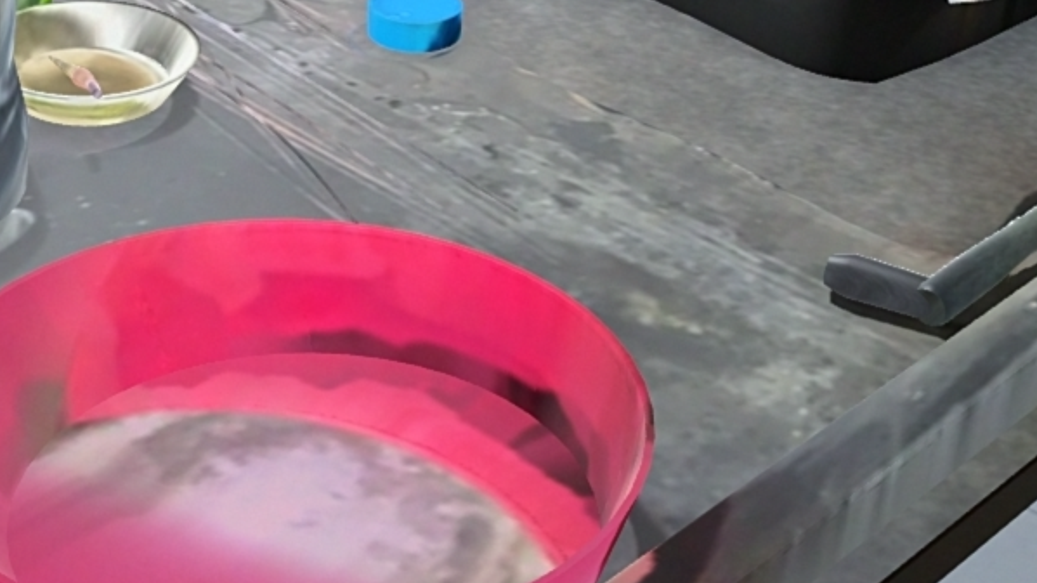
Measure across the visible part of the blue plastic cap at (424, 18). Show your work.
True size ≈ 3.0 cm
Endpoints: (368, 18), (461, 18)
Size in the image = 461 - 368 = 93 px
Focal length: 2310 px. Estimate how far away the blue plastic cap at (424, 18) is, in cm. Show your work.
Distance = focal length × true size / size in the image = 2310 × 3.0 / 93 = 74.5 cm
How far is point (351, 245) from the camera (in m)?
0.577
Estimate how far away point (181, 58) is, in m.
0.712
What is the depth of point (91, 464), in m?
0.543
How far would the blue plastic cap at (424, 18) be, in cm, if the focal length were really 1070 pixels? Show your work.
Distance = focal length × true size / size in the image = 1070 × 3.0 / 93 = 34.5 cm
